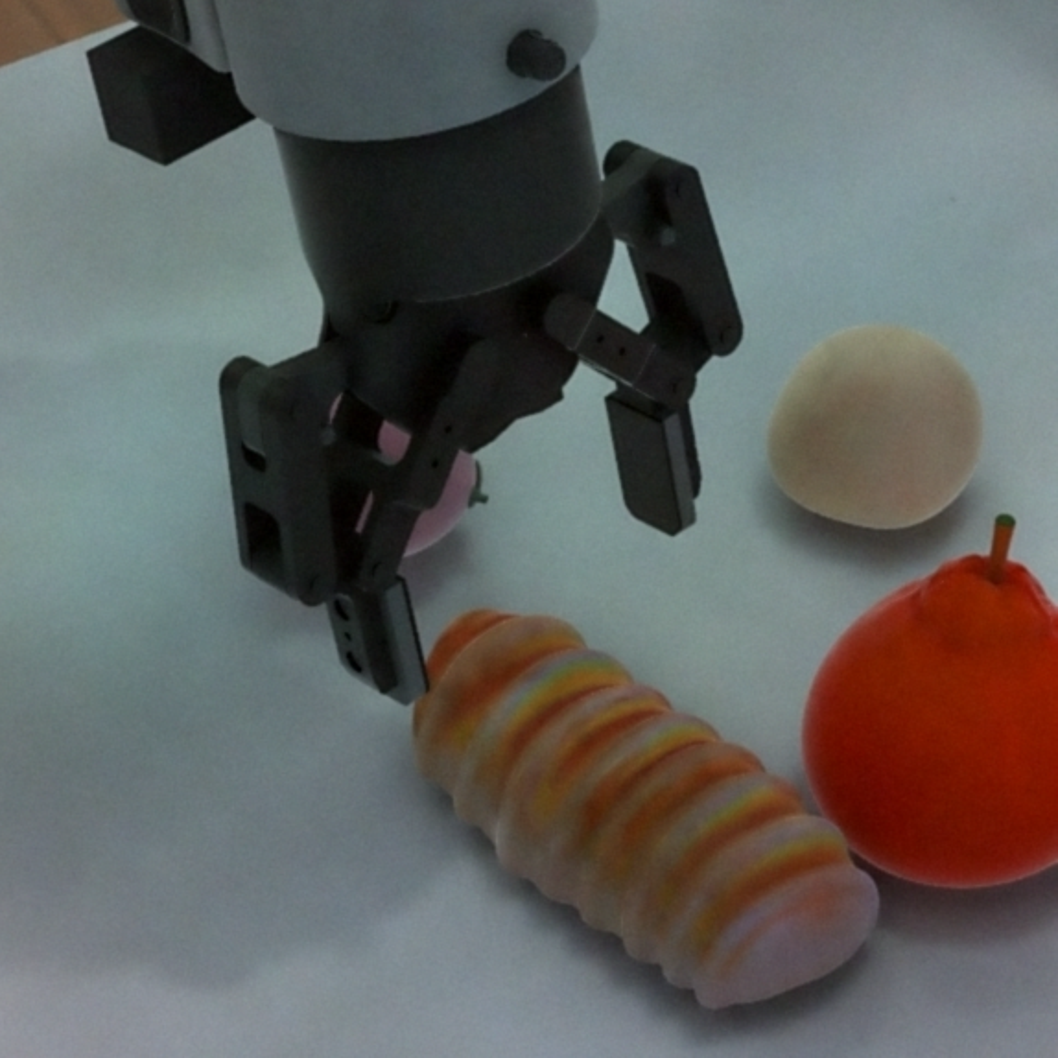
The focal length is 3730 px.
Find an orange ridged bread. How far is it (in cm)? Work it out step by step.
Location: (727, 915)
Edge pixels: (569, 904), (700, 718)
Apparent size = √((700 - 569)² + (904 - 718)²) = 228 px
Real size ≈ 6.1 cm
Depth = focal length × real size / apparent size = 3730 × 6.1 / 228 = 99.8 cm
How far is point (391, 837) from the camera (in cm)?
100.4
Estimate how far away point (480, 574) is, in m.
1.07
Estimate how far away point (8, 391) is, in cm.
113.5
